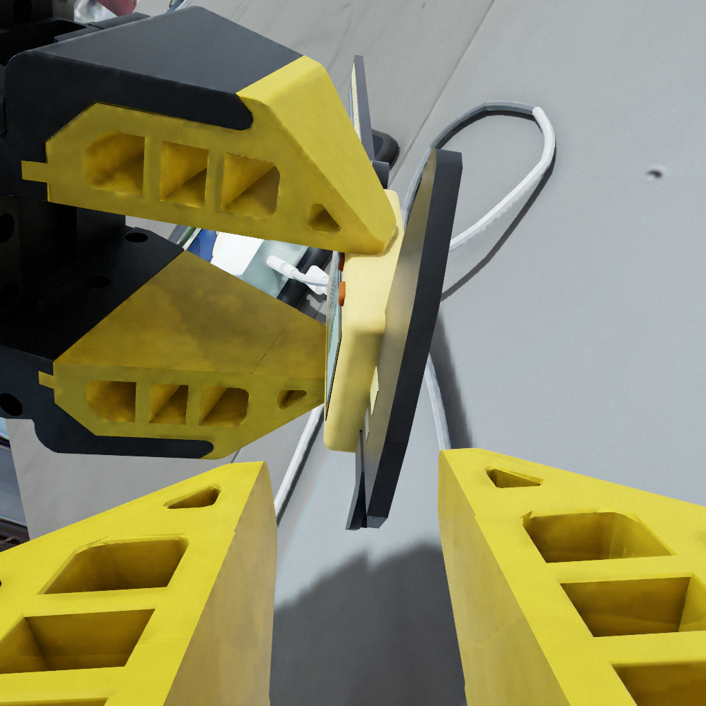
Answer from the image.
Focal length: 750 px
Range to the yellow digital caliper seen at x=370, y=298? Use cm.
13.0 centimetres
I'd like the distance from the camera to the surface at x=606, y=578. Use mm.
61 millimetres
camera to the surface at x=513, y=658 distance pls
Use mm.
61 millimetres
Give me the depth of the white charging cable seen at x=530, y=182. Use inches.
11.4 inches
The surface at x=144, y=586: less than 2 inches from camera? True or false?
False
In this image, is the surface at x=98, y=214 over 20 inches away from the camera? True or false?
False
